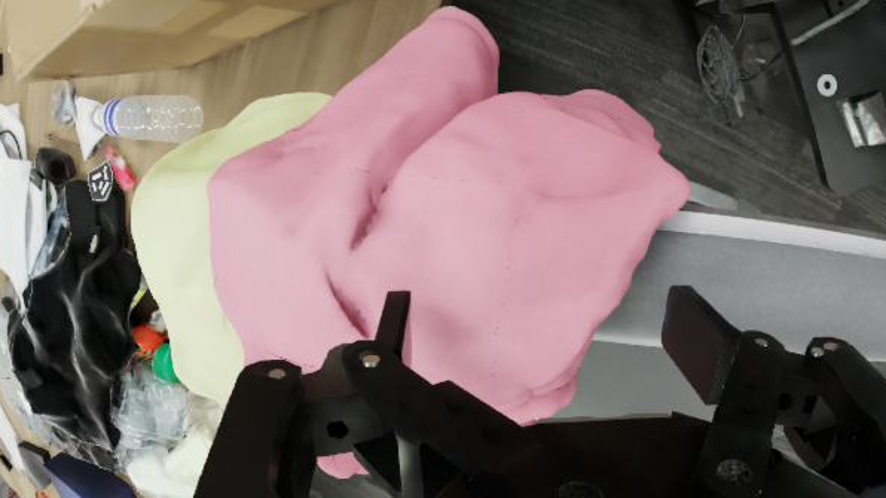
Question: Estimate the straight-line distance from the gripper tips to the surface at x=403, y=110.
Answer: 0.094 m.

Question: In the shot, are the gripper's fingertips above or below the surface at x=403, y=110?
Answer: Below.

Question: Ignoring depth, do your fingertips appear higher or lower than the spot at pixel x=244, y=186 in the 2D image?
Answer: Lower.

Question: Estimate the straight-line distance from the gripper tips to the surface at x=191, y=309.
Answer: 0.177 m.

